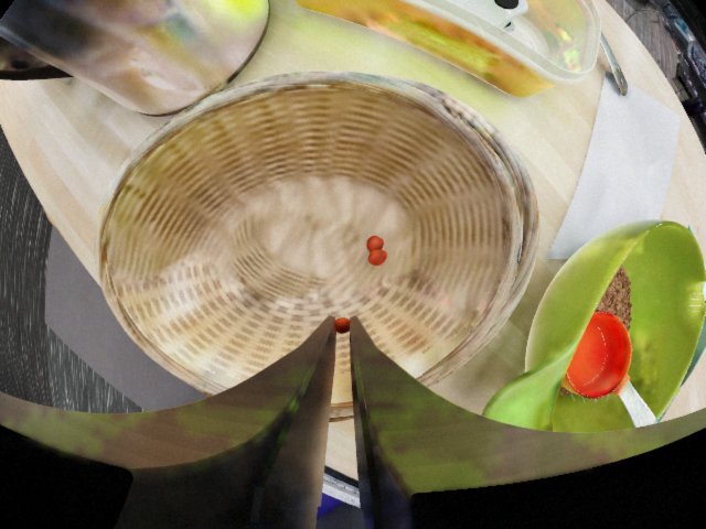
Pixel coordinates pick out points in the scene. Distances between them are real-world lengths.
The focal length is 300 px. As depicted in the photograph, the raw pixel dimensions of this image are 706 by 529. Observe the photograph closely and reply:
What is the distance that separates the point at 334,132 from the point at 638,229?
178 millimetres

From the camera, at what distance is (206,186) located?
14.0 cm

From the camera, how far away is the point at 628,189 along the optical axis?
0.609 ft

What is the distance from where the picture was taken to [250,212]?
6.27 inches

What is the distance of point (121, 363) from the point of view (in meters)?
1.280

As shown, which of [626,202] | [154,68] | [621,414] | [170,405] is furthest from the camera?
[170,405]

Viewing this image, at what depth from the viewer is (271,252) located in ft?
0.529

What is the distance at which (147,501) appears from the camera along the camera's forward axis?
0.010m

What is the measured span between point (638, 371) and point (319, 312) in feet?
0.974

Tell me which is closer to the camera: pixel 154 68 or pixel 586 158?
pixel 154 68

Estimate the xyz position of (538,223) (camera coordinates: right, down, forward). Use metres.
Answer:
(0.090, -0.020, 0.123)

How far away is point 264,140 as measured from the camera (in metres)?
0.129

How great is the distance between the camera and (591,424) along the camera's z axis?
0.562ft

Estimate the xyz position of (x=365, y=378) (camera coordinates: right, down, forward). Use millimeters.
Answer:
(3, 23, 56)

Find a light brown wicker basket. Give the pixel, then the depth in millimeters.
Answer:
(289, 175), 151 millimeters

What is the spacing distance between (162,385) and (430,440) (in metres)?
1.759

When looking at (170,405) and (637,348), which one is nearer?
(637,348)

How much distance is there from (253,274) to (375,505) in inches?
6.01
